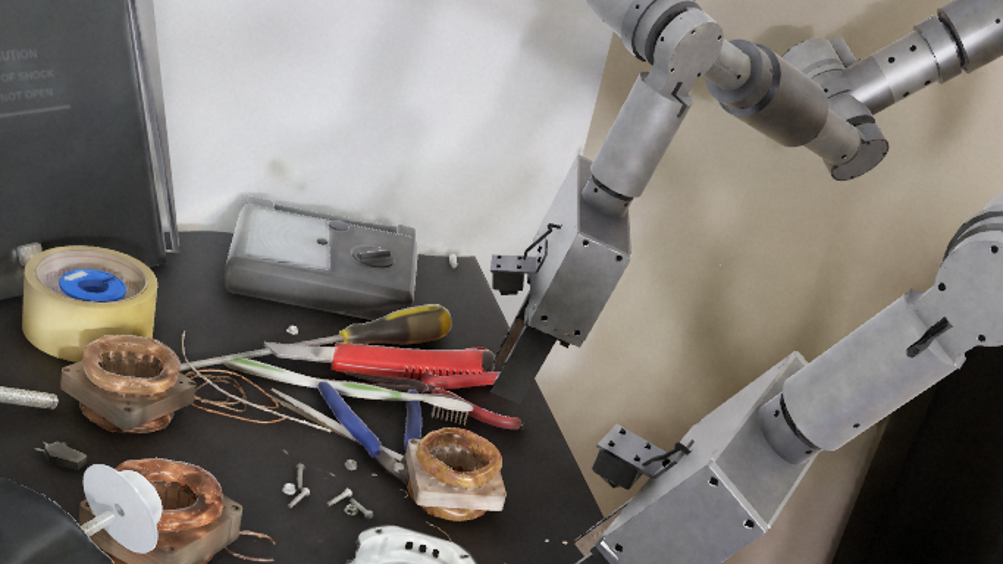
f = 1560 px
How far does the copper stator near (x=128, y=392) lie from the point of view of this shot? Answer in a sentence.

The camera is separated from the copper stator near (x=128, y=392) by 3.7 feet.

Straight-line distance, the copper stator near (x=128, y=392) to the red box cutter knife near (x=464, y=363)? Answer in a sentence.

A string stretched from the copper stator near (x=128, y=392) to the red box cutter knife near (x=464, y=363) would measure 1.0 feet.

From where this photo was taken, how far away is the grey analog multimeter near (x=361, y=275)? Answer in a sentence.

Measured from the camera, the grey analog multimeter near (x=361, y=275) is 4.5 feet away.

